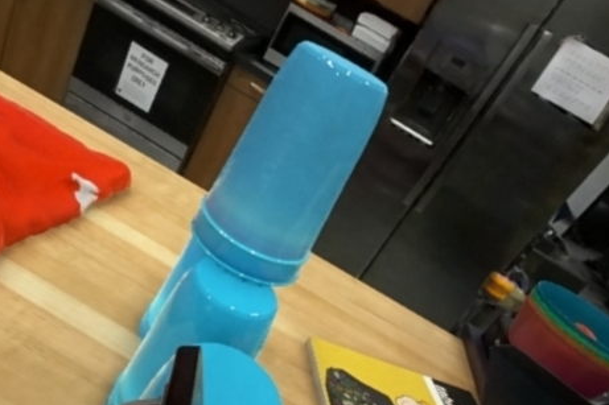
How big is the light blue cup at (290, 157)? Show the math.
Real span ≈ 12.1 cm
Edge pixels: (232, 272), (342, 57)
Span in pixels = sqrt((342 - 232)^2 + (272 - 57)^2) = 242 px
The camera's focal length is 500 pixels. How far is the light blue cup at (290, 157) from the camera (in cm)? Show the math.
Depth = focal length * real span / span in pixels = 500 * 12.1 / 242 = 25.0 cm
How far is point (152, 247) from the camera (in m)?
0.49
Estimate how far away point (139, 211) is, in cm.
53.0
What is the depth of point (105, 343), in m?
0.36
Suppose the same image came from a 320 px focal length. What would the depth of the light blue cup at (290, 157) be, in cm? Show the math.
Depth = focal length * real span / span in pixels = 320 * 12.1 / 242 = 16.0 cm
